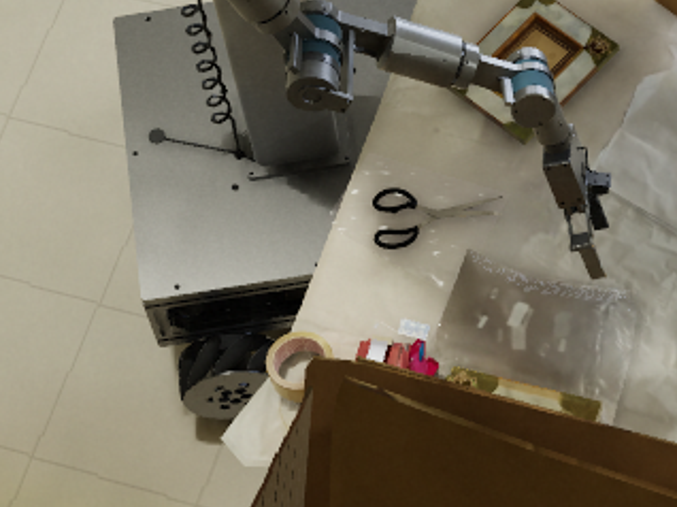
camera depth of point (x=618, y=444) - 3.70 m
the packing tape roll @ (x=277, y=354) camera depth - 4.05 m
nearer item, point (x=56, y=148) vs the black handled scissors @ (x=414, y=201) - the black handled scissors @ (x=414, y=201)
straight-line distance the black handled scissors @ (x=414, y=201) to the clear film sheet @ (x=433, y=243) - 0.08 m
point (x=254, y=452) camera range - 4.03 m
distance camera to the clear film sheet @ (x=433, y=243) - 4.15 m
camera depth of point (x=256, y=329) - 4.53 m
